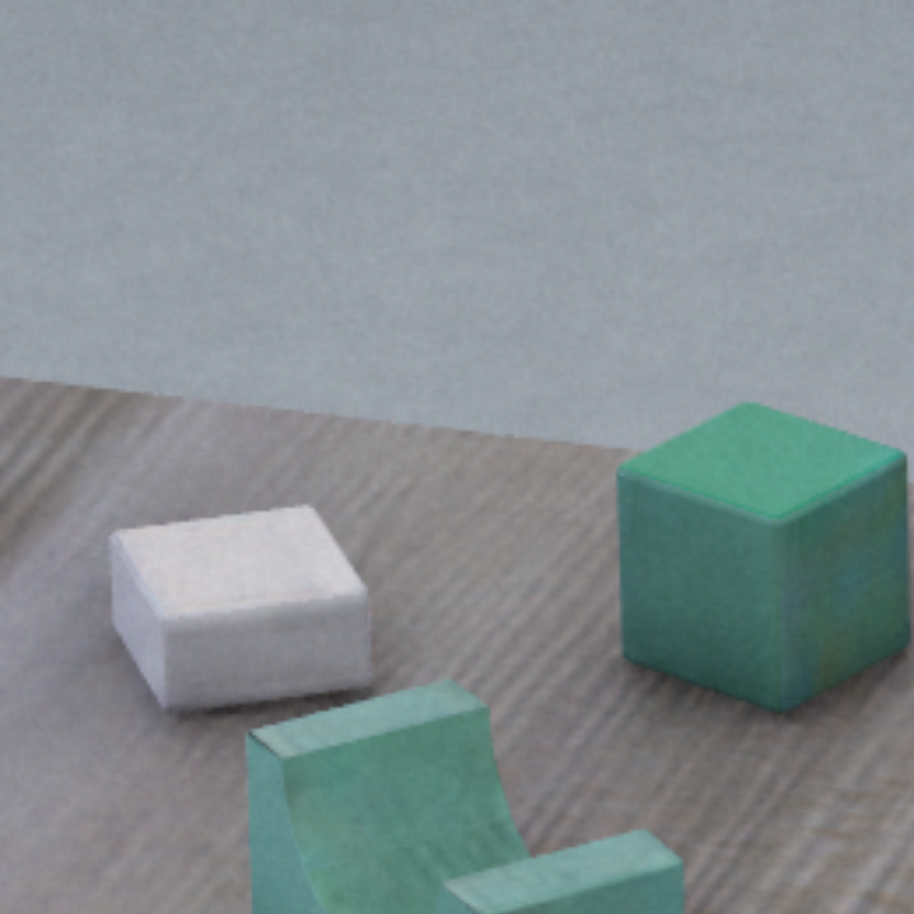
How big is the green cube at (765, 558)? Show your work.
Actual size: about 4.0 cm
Endpoints: (620, 558), (909, 558)
Apparent size = 909 - 620 = 289 px
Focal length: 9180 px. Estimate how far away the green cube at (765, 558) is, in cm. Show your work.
Depth = focal length * actual size / apparent size = 9180 * 4.0 / 289 = 127.1 cm
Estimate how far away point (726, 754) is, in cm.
123.4
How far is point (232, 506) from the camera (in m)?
1.31
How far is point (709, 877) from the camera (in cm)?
120.0
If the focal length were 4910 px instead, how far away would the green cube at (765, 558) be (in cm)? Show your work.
Depth = focal length * actual size / apparent size = 4910 * 4.0 / 289 = 68.0 cm
